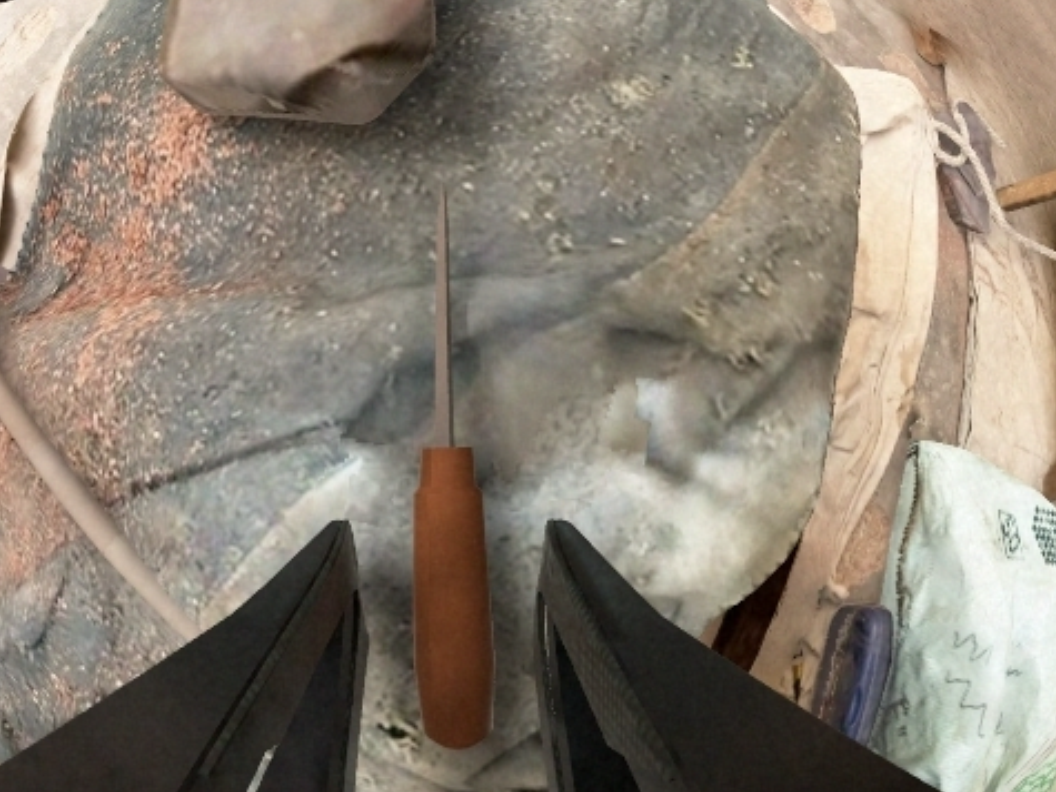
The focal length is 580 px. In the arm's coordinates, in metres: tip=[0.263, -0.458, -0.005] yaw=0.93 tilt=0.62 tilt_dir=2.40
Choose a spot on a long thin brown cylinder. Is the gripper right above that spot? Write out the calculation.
Long thin brown cylinder: at (10, 414)
Going straight down, the gripper lands at: (442, 546)
Offset right in the picture: about -0.102 m
Offset up in the picture: about 0.023 m
Picture right, in the arm's axes = (cos(yaw), sin(yaw)) = (cos(0.93), sin(0.93)) = (0.598, 0.802)
Picture up, in the arm's axes = (-sin(yaw), cos(yaw)) = (-0.802, 0.598)
Move = offset right * picture right + offset up * picture up = -0.102 * (0.598, 0.802) + 0.023 * (-0.802, 0.598) = (-0.079, -0.068) m
Goal = tip + move = (0.263, -0.458) + (-0.079, -0.068) = (0.184, -0.526) m
Distance to move = sqrt((-0.079)^2 + (-0.068)^2) = 0.104 m
Lined up (within 0.02 m)? 0.104 >= 0.02, so no
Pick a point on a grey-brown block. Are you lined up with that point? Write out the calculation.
Grey-brown block: at (316, 16)
Going straight down, the gripper lands at: (442, 546)
Offset right in the picture: about -0.026 m
Offset up in the picture: about 0.099 m
Picture right, in the arm's axes = (cos(yaw), sin(yaw)) = (cos(0.93), sin(0.93)) = (0.598, 0.802)
Picture up, in the arm's axes = (-sin(yaw), cos(yaw)) = (-0.802, 0.598)
Move = offset right * picture right + offset up * picture up = -0.026 * (0.598, 0.802) + 0.099 * (-0.802, 0.598) = (-0.095, 0.038) m
Goal = tip + move = (0.263, -0.458) + (-0.095, 0.038) = (0.168, -0.420) m
Distance to move = sqrt((-0.095)^2 + 0.038^2) = 0.102 m
Lined up (within 0.02 m)? 0.102 >= 0.02, so no
